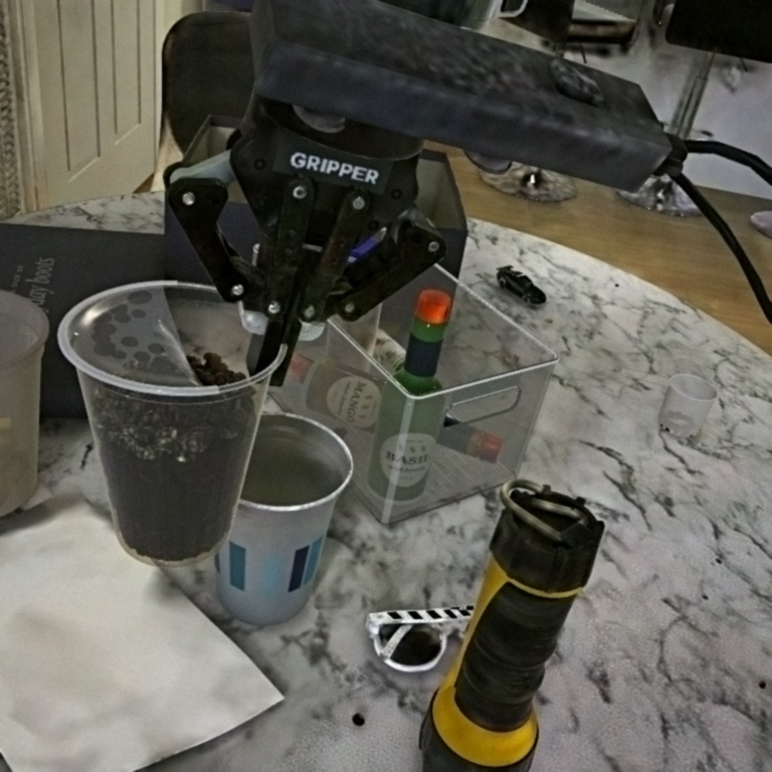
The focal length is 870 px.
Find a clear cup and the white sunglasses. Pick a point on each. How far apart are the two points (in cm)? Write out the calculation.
Clear cup: pixel (189, 374), depth: about 37.7 cm
White sunglasses: pixel (401, 630), depth: about 58.3 cm
Offset across the image: about 19.4 cm
Depth offset = 58.3 - 37.7 = 20.6 cm
Distance = sqrt(offset across the image^2 + depth offset^2) = sqrt(19.4^2 + 20.6^2) = 28.3 cm
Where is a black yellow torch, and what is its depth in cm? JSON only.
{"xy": [542, 553], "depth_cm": 40.0}
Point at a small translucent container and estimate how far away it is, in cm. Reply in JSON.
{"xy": [683, 403], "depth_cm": 83.9}
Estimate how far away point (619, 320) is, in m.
1.055
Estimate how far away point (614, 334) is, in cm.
102.2
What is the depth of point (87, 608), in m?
0.575
